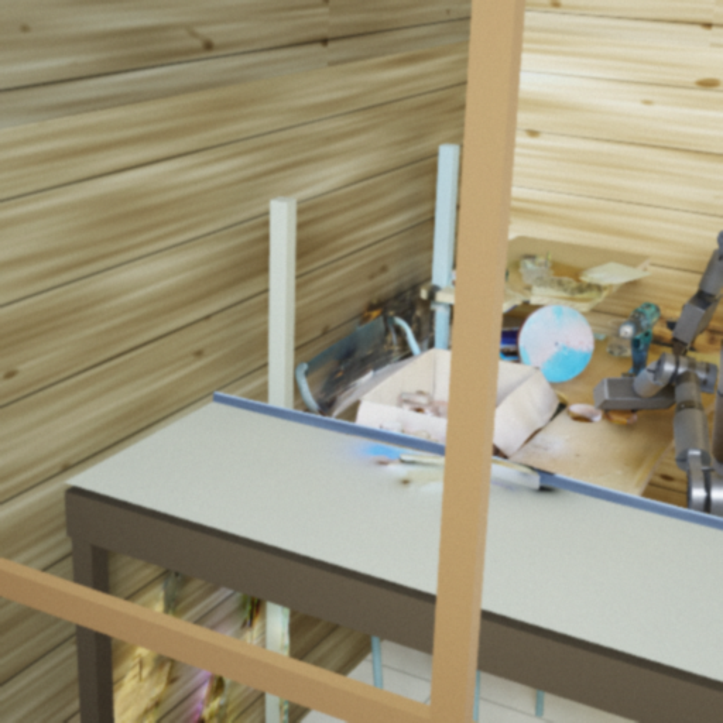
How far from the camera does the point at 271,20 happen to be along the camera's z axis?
2320mm

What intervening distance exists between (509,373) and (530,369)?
0.051m

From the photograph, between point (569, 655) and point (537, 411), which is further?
point (537, 411)

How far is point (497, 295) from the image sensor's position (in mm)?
1206

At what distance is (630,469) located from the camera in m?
2.485

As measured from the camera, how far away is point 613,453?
255.2 cm

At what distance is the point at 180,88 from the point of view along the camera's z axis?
2.122m

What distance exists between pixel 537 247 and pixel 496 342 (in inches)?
85.06

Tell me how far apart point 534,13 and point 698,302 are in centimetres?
95.4

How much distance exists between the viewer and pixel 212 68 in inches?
86.25

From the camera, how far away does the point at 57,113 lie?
73.95 inches

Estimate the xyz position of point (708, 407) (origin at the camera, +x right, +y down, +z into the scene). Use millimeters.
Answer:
(751, 99, 2812)

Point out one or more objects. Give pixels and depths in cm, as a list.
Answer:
- green cordless power drill [641, 318]: 272.6 cm

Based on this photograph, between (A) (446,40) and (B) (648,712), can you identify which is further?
(A) (446,40)

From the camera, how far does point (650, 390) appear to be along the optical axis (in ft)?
8.063

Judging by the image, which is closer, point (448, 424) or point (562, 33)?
point (448, 424)

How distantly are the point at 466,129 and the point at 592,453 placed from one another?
4.864 ft

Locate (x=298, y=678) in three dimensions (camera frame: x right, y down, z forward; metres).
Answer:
(-0.070, 0.355, 1.453)
